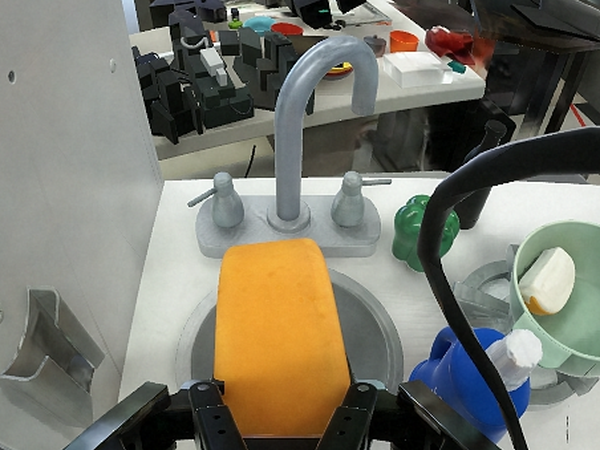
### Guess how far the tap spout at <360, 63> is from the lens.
11.6 in.

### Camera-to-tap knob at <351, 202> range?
13.3 in.

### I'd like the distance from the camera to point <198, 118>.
32.4 in.

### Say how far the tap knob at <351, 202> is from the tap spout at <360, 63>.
4.2 in.

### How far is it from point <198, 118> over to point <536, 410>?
29.6 in.

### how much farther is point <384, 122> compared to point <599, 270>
50.7 in.

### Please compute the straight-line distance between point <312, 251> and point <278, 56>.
31.3 in.

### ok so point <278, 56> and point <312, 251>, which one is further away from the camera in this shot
Point <278, 56>.

